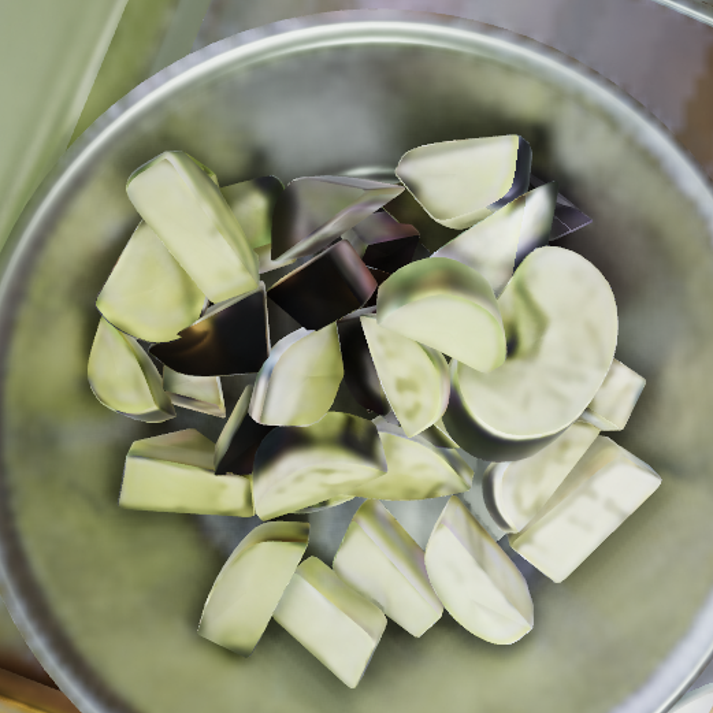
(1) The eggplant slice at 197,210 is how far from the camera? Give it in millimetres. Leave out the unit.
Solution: 297
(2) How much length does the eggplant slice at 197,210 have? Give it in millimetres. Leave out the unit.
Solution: 55
